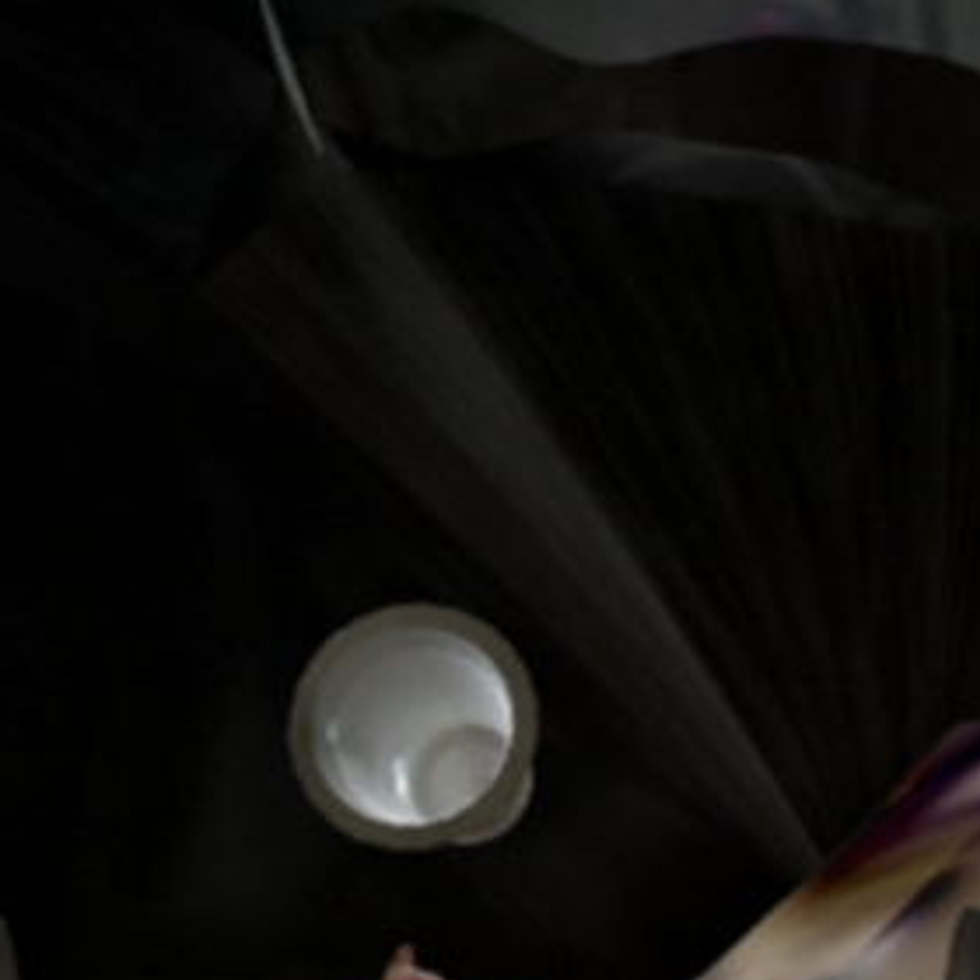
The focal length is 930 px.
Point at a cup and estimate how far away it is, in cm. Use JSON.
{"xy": [407, 743], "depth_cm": 18.6}
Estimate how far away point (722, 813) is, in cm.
18.4
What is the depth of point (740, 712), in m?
0.191
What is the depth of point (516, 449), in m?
0.224
